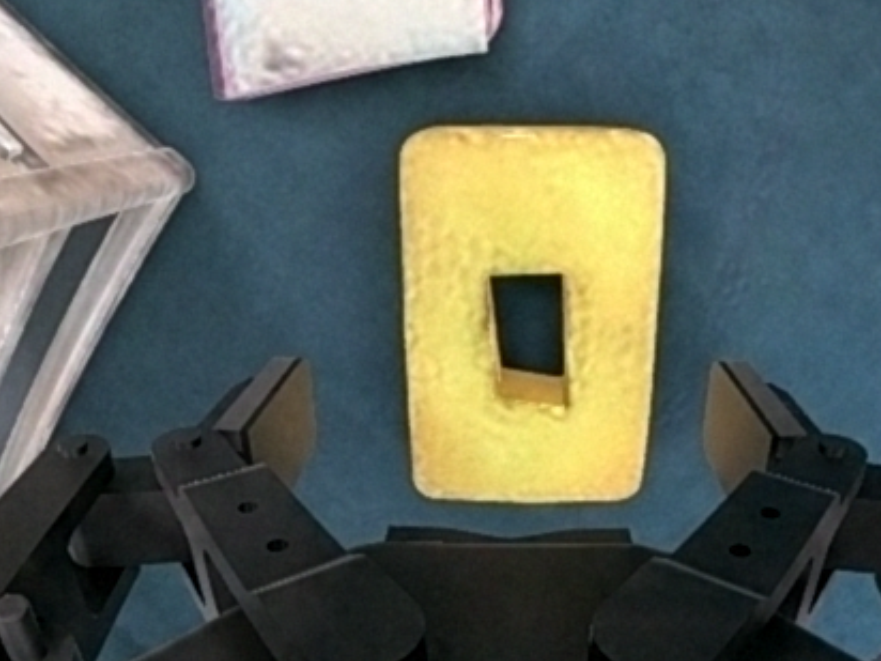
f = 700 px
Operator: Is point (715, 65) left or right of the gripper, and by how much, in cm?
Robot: 6 centimetres to the right, more or less.
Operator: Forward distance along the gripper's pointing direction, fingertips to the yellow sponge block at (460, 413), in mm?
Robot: Close to 42 millimetres.
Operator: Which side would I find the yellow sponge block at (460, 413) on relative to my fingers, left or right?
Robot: Easy: left.
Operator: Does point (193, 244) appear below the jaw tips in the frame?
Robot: No.
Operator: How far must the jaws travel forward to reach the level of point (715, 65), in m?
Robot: Close to 0.07 metres.
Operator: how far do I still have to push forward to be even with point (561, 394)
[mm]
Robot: 51 millimetres ahead.
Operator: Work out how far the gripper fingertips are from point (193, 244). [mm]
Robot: 126 millimetres.
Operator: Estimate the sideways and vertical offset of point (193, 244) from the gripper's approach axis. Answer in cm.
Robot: The gripper should go 10 centimetres to the left and 2 centimetres up.
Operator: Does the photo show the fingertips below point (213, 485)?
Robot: No.
